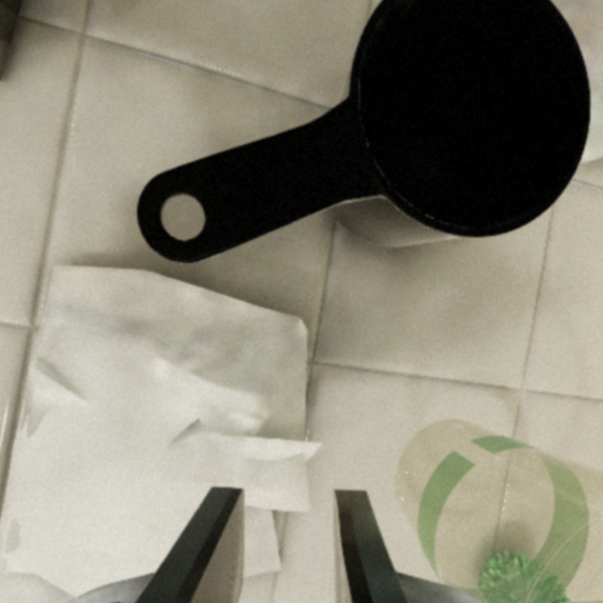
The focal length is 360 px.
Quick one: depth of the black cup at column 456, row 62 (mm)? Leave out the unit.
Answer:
136
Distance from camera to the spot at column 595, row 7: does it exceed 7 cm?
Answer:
yes
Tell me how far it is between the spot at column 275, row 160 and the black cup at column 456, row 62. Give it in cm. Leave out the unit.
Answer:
9.5
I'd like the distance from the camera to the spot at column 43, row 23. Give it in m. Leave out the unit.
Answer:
0.138
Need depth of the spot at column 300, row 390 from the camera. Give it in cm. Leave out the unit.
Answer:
12.9
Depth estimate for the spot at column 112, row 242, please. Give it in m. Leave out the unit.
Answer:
0.143
